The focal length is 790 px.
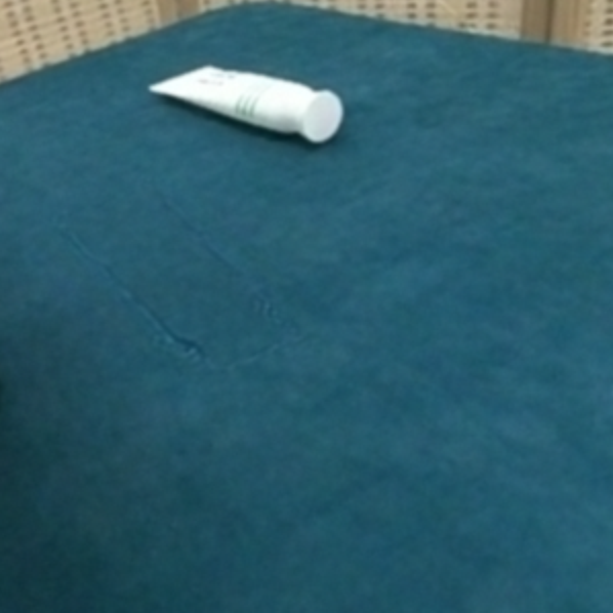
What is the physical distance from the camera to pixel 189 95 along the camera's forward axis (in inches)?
22.39

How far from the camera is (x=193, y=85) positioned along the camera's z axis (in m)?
0.573

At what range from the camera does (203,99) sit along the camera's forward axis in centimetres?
55.6

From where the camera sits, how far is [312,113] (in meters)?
0.485

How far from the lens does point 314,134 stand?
49.2 centimetres
